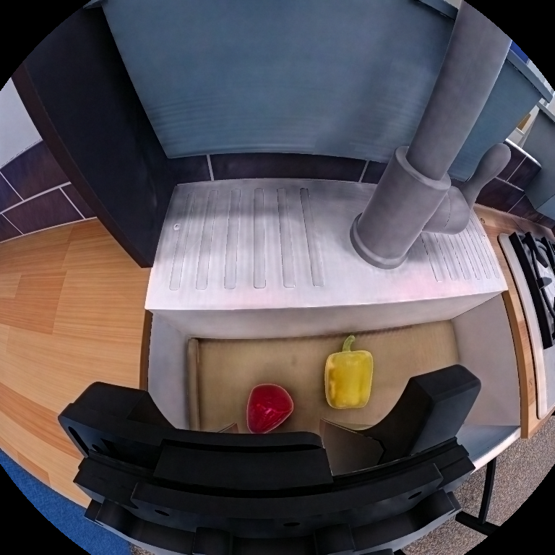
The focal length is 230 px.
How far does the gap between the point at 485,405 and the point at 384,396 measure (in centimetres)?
13.8

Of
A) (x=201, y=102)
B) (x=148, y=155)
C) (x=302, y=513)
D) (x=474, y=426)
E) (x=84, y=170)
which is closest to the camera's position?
(x=302, y=513)

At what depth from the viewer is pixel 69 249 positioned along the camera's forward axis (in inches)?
5.83

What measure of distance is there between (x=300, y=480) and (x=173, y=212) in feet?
0.603

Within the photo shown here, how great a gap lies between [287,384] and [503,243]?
287mm

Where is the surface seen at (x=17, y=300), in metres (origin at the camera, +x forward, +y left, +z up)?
(0.122, 0.259, -0.023)

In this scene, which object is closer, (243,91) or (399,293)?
(243,91)

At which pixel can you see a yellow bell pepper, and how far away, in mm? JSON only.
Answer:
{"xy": [357, 381], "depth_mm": 168}

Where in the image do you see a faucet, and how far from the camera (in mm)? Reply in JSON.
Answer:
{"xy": [448, 123], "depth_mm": 62}

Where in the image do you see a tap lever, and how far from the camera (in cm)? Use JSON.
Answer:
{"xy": [459, 198], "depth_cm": 10.8}

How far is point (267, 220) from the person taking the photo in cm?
16.4

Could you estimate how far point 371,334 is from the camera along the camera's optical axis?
0.744 ft

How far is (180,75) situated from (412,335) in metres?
0.301

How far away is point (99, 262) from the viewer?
0.144m

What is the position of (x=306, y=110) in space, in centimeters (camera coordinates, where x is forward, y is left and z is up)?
(9.7, -1.5, 8.7)

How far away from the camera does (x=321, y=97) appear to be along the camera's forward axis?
89mm

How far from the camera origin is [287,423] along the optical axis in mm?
192

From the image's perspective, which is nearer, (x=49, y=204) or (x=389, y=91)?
(x=389, y=91)

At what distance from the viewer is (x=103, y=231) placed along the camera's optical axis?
157 mm

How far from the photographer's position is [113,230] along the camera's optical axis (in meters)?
0.103
